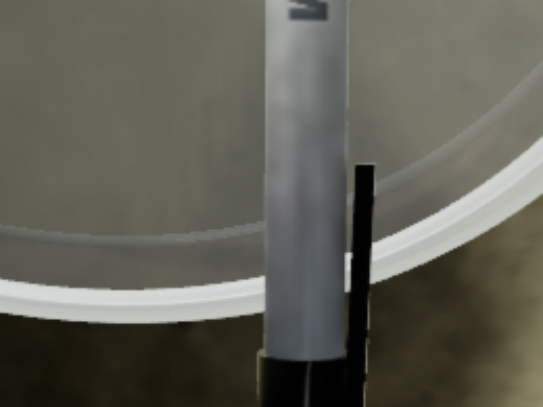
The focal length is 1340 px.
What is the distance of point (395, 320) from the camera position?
0.233 m

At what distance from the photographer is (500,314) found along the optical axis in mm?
231

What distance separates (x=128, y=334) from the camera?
0.238 meters

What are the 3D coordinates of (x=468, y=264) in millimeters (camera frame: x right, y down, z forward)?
(33, 10, 224)

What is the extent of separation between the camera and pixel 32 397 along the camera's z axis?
249mm

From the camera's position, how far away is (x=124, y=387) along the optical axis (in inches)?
9.69

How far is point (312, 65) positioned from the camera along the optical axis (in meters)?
0.132

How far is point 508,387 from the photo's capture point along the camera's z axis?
0.797 ft

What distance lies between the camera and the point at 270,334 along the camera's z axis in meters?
0.136

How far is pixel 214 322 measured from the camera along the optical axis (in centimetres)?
23.5
